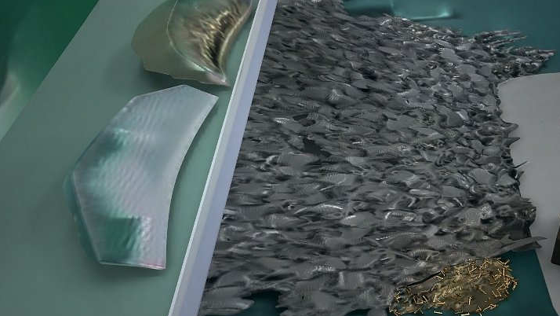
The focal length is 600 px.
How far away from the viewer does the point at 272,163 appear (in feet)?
2.88

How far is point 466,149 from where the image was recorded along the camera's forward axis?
0.82 meters

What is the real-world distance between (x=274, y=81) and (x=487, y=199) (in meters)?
0.42

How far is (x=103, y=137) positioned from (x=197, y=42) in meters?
0.15

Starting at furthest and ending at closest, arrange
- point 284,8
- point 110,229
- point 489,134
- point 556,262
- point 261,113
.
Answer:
point 284,8 → point 261,113 → point 489,134 → point 556,262 → point 110,229

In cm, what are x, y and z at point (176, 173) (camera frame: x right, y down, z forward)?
(-7.8, 1.2, 45.3)

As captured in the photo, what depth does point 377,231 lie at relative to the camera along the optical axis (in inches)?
29.69

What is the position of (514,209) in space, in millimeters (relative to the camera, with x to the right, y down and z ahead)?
(295, 65, 751)

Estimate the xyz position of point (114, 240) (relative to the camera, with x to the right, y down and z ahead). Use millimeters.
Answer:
(-108, 54, 393)

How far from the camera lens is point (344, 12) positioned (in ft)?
3.90

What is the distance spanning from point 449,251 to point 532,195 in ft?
0.50

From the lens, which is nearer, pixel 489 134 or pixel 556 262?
pixel 556 262

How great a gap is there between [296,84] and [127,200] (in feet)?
2.03

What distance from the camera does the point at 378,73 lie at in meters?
0.98

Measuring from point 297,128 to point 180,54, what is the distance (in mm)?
410

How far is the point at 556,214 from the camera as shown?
29.38 inches

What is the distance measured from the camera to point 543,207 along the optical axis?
75.7 centimetres

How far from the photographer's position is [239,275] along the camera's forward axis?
73.9 centimetres

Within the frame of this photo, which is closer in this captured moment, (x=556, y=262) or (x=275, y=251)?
(x=556, y=262)

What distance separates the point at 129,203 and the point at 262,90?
61.5 centimetres

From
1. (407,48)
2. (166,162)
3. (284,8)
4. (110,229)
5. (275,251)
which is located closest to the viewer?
(110,229)

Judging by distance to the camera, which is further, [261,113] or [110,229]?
[261,113]

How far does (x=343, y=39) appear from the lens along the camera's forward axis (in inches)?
43.01
